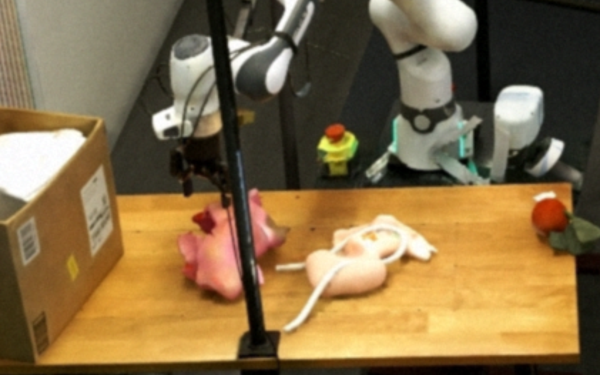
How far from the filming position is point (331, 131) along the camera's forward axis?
4.665 meters

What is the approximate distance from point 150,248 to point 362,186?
574mm

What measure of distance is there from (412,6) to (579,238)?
0.626 m

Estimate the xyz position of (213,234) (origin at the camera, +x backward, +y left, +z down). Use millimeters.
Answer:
(-4224, 173, 93)

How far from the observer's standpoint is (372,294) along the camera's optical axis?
4062mm

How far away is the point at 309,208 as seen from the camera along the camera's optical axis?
4347 millimetres

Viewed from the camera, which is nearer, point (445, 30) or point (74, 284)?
point (74, 284)

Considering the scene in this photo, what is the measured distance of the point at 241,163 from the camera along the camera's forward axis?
3.729 m

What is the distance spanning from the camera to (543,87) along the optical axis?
16.346ft

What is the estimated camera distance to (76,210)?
4010 millimetres

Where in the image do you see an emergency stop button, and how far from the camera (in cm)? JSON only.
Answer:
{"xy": [341, 143], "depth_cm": 467.0}

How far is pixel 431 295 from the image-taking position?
4041 millimetres

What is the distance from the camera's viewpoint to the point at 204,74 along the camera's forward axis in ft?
12.897

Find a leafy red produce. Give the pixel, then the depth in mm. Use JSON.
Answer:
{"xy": [550, 211], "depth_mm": 4132}

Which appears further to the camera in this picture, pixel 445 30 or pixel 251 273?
pixel 445 30

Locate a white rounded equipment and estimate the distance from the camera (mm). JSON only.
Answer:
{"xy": [523, 109], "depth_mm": 4441}

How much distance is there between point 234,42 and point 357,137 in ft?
2.912

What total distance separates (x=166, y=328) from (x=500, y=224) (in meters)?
0.714

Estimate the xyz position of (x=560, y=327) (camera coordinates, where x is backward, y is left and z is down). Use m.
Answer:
(-3.919, -0.479, 0.257)

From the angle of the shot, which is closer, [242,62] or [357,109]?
[242,62]
